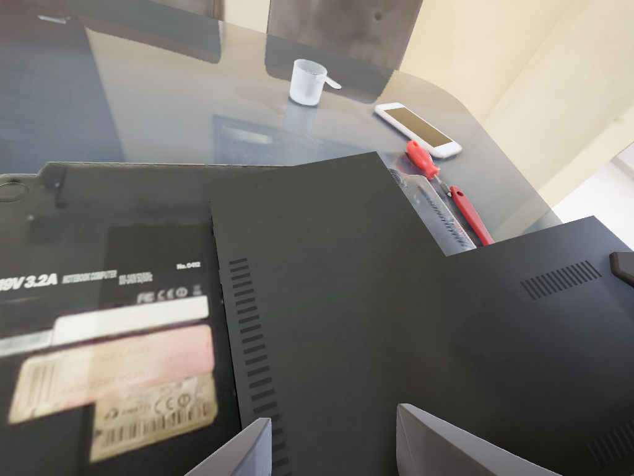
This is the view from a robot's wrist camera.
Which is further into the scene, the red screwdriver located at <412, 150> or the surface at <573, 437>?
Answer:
red screwdriver located at <412, 150>
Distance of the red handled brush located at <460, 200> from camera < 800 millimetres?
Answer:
Yes.
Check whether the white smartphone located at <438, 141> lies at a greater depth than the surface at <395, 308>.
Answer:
Yes.
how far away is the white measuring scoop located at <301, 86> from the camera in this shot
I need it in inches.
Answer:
15.6
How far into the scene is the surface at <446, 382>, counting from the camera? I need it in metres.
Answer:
0.108
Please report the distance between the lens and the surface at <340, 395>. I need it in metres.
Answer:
0.104
